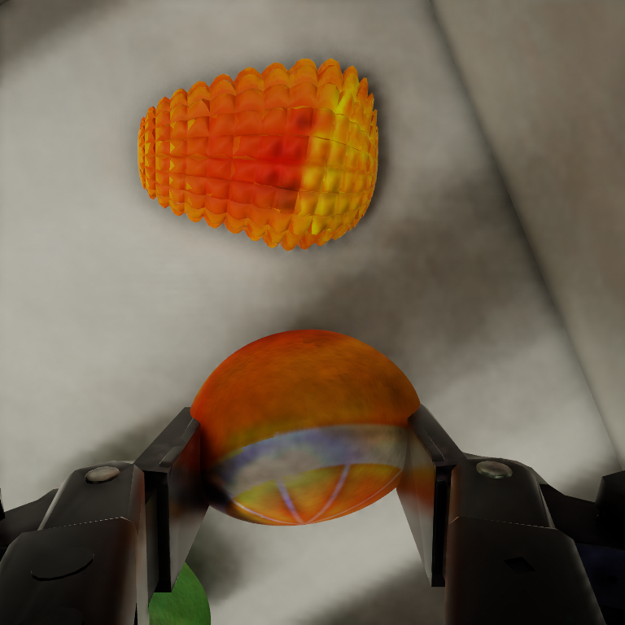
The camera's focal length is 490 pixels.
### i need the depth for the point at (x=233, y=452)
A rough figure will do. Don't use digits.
four inches

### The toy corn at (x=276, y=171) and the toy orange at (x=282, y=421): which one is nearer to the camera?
the toy orange

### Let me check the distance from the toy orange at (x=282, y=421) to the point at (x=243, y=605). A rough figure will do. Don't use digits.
five inches

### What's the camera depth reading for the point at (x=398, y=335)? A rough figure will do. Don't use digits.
six inches

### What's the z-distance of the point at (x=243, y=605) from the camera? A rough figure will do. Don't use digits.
seven inches

